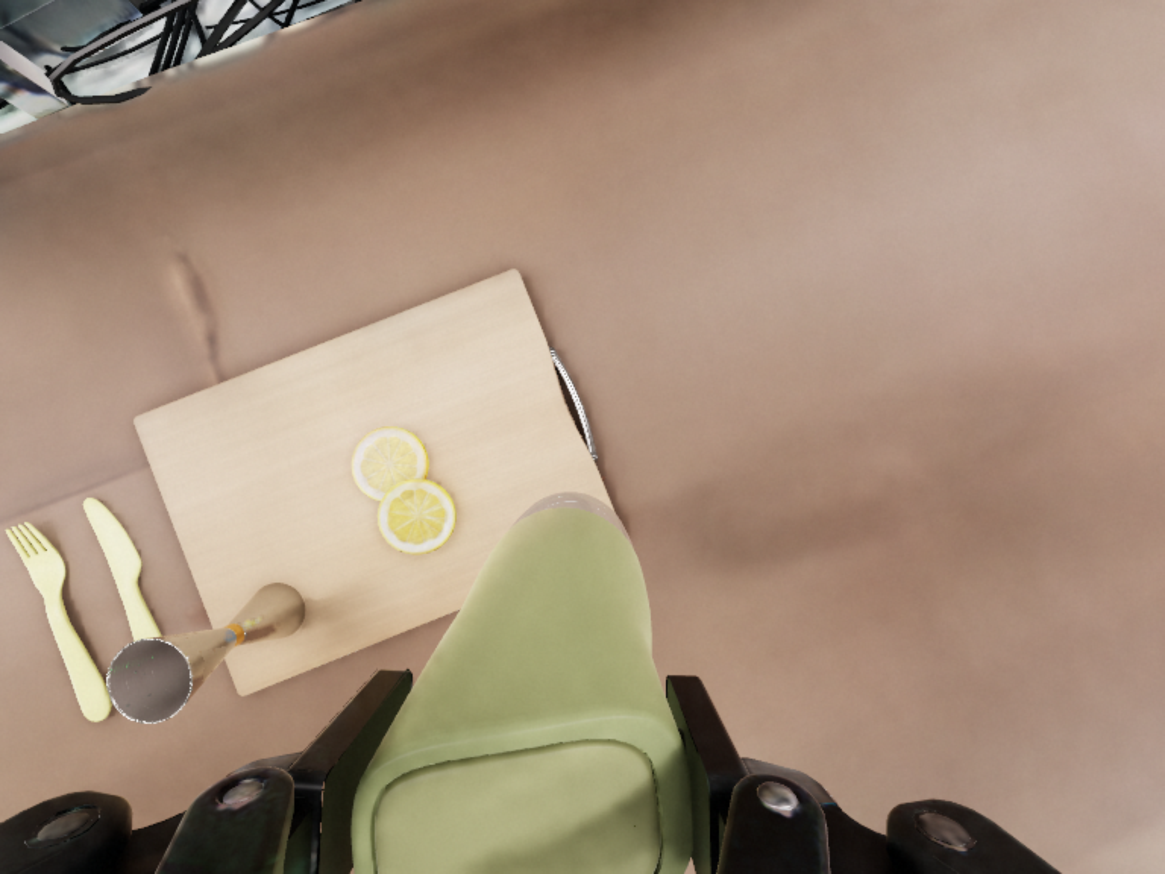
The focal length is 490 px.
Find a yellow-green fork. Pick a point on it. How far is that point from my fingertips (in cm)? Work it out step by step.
Where the fingertips would meet: at (546, 712), depth ≈ 11.3 cm
Yellow-green fork: at (79, 672), depth ≈ 39.0 cm
Forward = object depth - fingertip depth = 39.0 - 11.3 = 27.7 cm
Right of the fingertips ≈ -39.5 cm
Down from the fingertips ≈ 12.5 cm
Total distance = √(forward² + right² + down²) = √(27.7² + (-39.5)² + 12.5²) = 49.8 cm
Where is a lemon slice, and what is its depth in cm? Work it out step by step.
Pixel: (402, 448)
Opposite edges: (353, 477), (422, 443)
Size in the image = √((422 - 353)² + (477 - 443)²) = 77 px
Physical size ≈ 6.1 cm
Distance from the camera = focal length · physical size / size in the image = 490 · 6.1 / 77 = 38.8 cm
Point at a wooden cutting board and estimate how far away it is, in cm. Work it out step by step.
Pixel: (260, 475)
Opposite edges: (329, 341), (437, 617)
Size in the image = √((437 - 329)² + (617 - 341)²) = 296 px
Physical size ≈ 23.7 cm
Distance from the camera = focal length · physical size / size in the image = 490 · 23.7 / 296 = 39.2 cm
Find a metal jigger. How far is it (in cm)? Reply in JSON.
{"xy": [152, 691], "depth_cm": 28.6}
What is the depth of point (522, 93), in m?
0.409
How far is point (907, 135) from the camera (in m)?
0.412
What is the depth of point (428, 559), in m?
0.388
